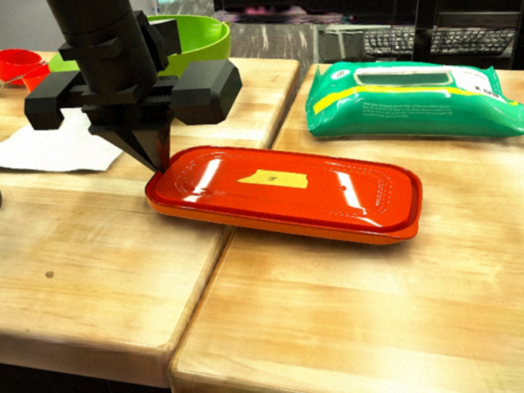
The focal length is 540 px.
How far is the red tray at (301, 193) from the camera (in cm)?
49.2
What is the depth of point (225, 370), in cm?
34.3
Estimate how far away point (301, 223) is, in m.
0.43
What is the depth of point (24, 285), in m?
0.42
